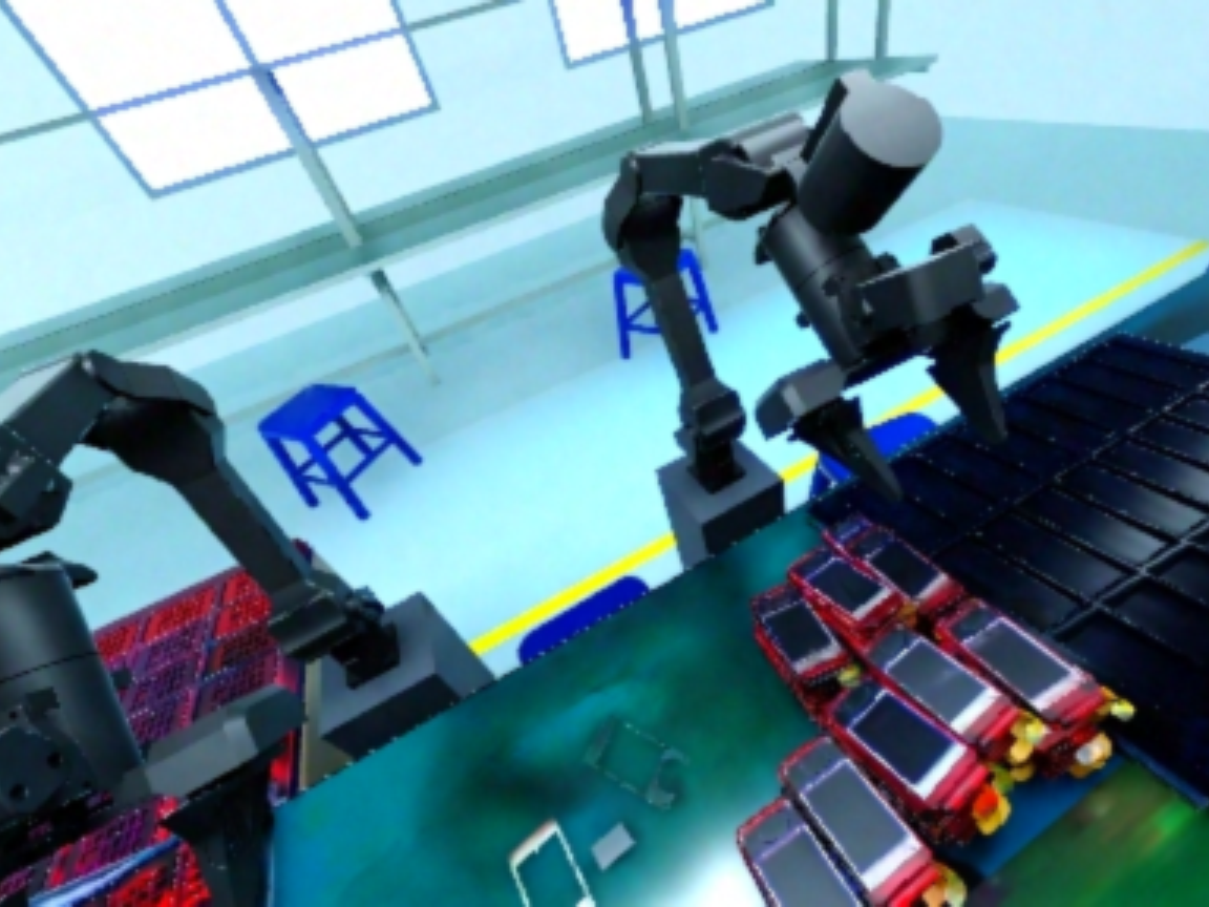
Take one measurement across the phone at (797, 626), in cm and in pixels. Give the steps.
Physical span ≈ 11.1 cm
Endpoints: (774, 589), (833, 683)
Span in the image = √((833 - 774)² + (683 - 589)²) = 111 px
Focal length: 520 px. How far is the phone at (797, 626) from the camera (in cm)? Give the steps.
Distance = focal length · physical span / span in the image = 520 · 11.1 / 111 = 52.0 cm
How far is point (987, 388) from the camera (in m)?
0.35
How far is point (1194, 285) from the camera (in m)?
0.87
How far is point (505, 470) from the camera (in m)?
2.11
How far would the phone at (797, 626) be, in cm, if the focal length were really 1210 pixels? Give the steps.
Distance = focal length · physical span / span in the image = 1210 · 11.1 / 111 = 121.0 cm
